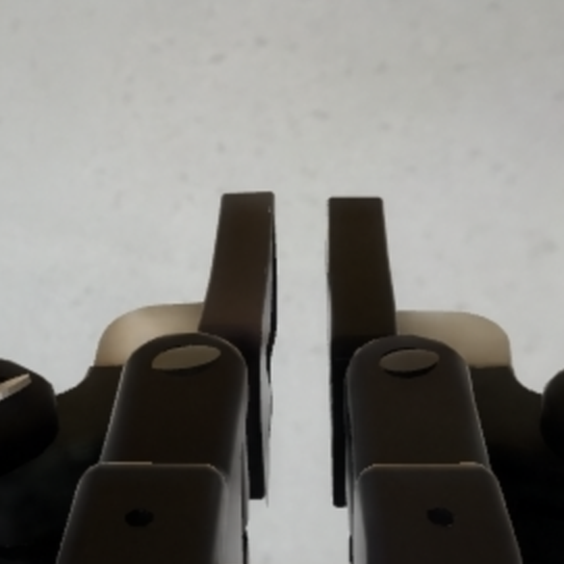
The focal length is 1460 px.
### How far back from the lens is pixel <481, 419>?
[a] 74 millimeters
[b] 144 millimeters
[b] 144 millimeters

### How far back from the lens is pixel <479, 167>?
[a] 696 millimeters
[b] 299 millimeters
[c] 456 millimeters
[c] 456 millimeters

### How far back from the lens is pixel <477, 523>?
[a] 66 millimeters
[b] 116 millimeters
[b] 116 millimeters

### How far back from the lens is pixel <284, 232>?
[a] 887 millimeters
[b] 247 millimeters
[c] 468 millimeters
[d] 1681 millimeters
[c] 468 millimeters

